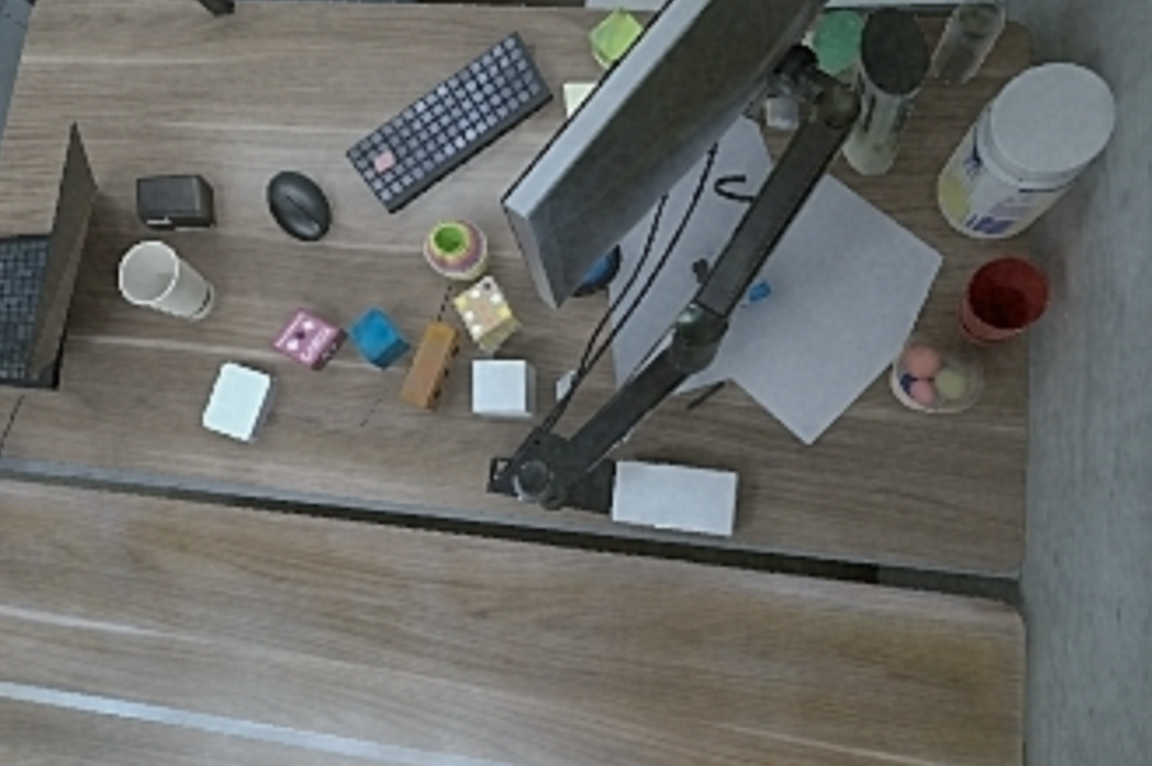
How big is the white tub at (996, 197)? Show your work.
Physical size ≈ 21.9 cm
Edges: (950, 223), (1097, 77)
Apparent size = sqrt((1097 - 950)^2 + (223 - 77)^2) = 207 px
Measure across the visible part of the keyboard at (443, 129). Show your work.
Physical size ≈ 28.0 cm
Edges: (367, 184), (535, 65)
Apparent size = sqrt((535 - 367)^2 + (184 - 65)^2) = 206 px
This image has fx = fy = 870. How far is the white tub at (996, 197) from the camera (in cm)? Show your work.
Depth = focal length * physical size / apparent size = 870 * 21.9 / 207 = 92.0 cm
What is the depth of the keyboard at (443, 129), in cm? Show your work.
Depth = focal length * physical size / apparent size = 870 * 28.0 / 206 = 118.3 cm
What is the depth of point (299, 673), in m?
1.081
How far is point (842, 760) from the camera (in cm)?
93.9
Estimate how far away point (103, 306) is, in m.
1.275
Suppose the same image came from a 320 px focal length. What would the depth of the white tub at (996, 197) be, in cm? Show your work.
Depth = focal length * physical size / apparent size = 320 * 21.9 / 207 = 33.9 cm
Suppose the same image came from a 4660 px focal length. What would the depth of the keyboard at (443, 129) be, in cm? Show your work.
Depth = focal length * physical size / apparent size = 4660 * 28.0 / 206 = 633.4 cm
